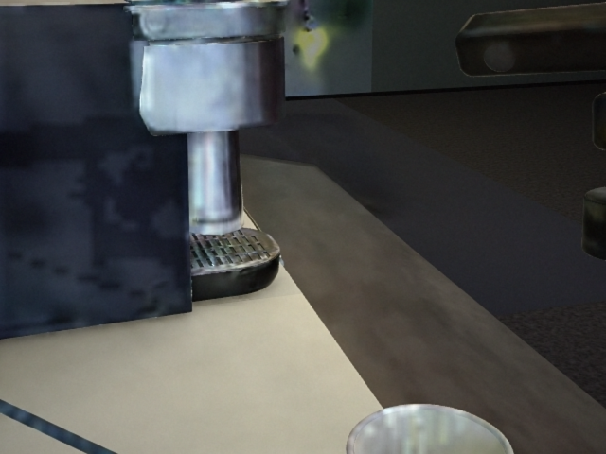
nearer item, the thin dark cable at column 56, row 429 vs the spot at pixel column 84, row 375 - the thin dark cable at column 56, row 429
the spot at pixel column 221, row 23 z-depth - 757 mm
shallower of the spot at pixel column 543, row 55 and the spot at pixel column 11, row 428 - the spot at pixel column 543, row 55
